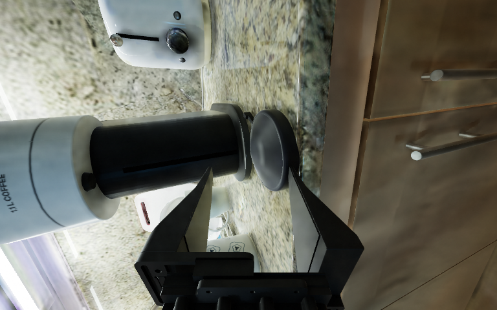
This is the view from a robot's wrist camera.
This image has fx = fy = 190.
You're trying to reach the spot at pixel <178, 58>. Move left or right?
left
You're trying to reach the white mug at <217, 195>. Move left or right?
left
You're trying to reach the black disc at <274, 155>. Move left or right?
right
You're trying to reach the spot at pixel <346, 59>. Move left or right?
right
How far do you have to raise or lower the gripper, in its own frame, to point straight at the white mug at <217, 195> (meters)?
down 0.251
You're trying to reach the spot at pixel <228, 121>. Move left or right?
left
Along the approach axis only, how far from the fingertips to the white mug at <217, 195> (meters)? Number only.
0.238
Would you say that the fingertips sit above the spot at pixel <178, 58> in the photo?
no
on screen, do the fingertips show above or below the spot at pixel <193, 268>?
above
